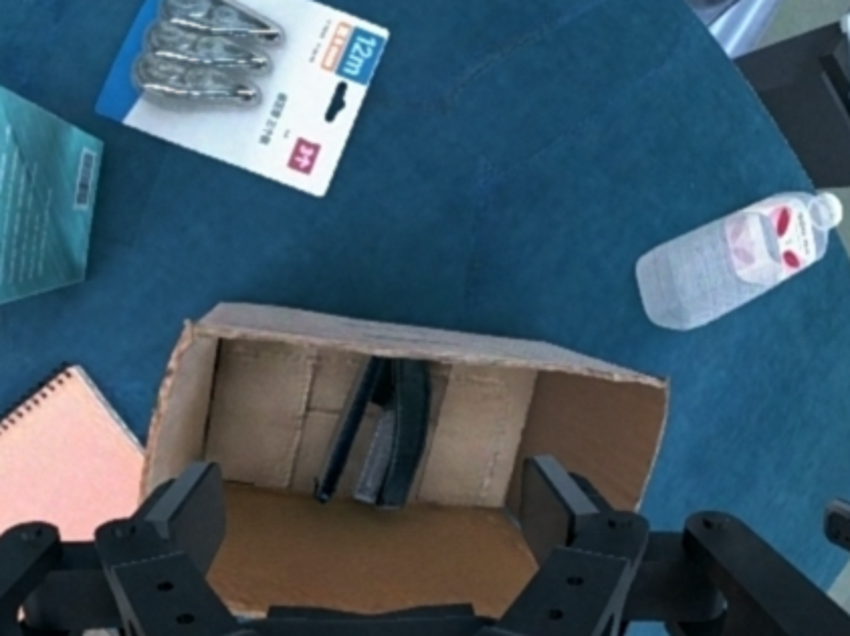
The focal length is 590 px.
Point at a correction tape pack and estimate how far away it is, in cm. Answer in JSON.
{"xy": [237, 67], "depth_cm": 33.7}
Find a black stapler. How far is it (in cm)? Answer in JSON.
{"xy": [390, 489], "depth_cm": 35.5}
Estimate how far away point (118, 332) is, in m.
0.357
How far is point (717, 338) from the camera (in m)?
0.427
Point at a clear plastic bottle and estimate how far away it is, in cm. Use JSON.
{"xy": [699, 289], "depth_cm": 35.4}
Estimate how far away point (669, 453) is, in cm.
42.7
